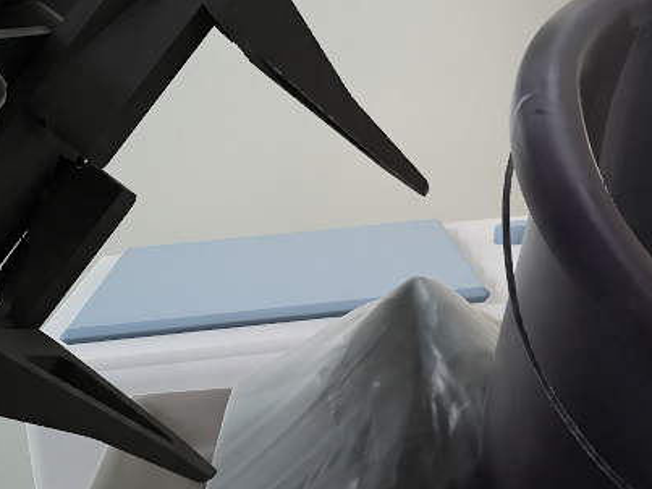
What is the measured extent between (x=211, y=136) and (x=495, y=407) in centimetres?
131.4

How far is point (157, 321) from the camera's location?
1.153 m

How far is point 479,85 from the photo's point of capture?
180.7cm

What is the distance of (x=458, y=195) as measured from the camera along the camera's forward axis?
6.010 ft

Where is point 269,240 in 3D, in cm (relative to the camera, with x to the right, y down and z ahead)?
(-6.3, -0.4, 151.4)

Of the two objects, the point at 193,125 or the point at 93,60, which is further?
the point at 193,125

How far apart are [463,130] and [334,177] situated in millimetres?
189

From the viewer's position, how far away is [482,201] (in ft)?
6.017

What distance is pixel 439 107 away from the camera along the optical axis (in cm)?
181.1

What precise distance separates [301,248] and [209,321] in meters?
0.305

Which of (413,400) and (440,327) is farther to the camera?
(440,327)

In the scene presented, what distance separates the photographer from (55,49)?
0.365 metres

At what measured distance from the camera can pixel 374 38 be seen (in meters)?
1.794

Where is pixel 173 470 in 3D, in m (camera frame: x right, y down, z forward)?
(-0.042, 0.063, 0.375)

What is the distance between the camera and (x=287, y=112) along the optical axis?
5.935 feet

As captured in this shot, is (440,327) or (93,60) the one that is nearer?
(93,60)

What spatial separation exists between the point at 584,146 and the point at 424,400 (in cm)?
17.6
